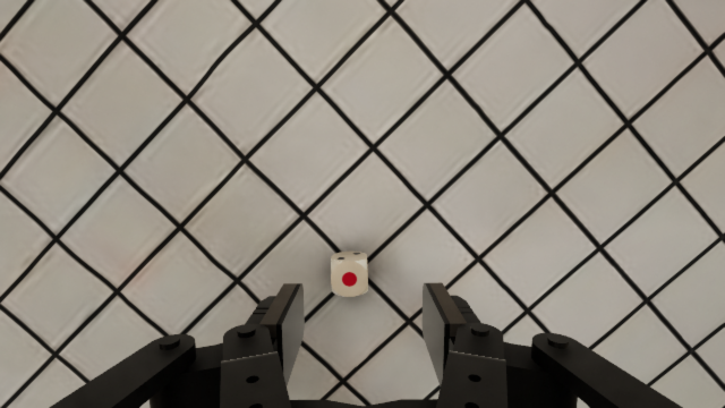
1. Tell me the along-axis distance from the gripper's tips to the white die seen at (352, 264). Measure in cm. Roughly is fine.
3 cm
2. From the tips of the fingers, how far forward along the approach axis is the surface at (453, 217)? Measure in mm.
48 mm
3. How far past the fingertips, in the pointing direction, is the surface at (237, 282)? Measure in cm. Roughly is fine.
5 cm
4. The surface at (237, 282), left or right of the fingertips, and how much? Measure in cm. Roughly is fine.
6 cm left
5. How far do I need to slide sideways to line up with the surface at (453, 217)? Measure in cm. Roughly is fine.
4 cm right
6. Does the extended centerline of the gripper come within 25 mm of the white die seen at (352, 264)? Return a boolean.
True
